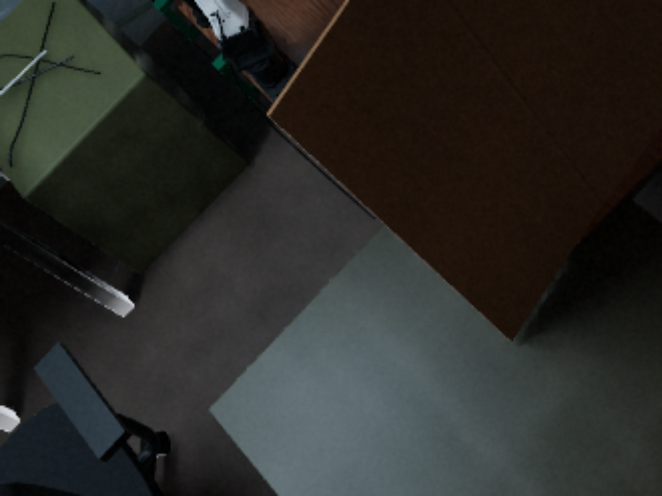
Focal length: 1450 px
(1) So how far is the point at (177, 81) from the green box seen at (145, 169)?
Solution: 1.7 feet.
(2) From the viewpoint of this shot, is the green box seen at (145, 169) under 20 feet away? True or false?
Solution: True.
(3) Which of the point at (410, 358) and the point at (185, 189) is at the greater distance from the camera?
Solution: The point at (185, 189).
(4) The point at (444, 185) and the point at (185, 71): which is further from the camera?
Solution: The point at (185, 71).
